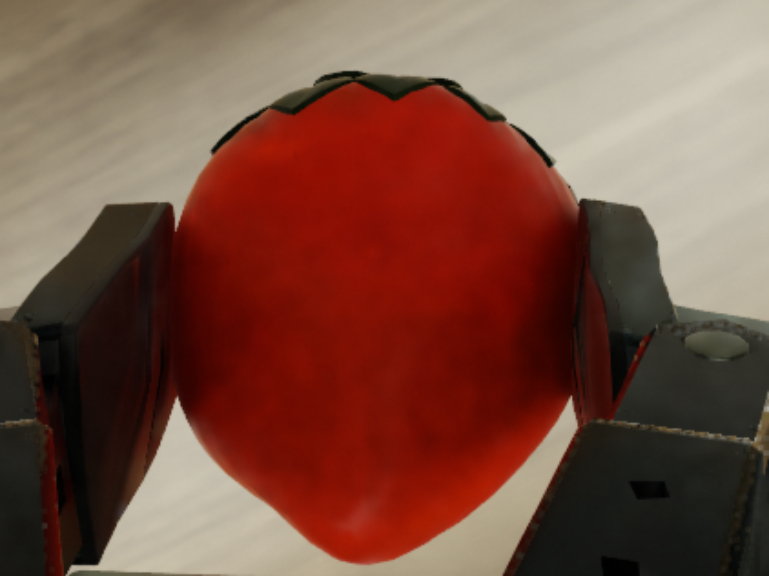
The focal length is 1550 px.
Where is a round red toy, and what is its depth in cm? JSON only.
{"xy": [412, 390], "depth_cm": 14.5}
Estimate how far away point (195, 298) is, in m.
0.152
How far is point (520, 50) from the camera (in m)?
0.299
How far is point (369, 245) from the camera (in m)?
0.145
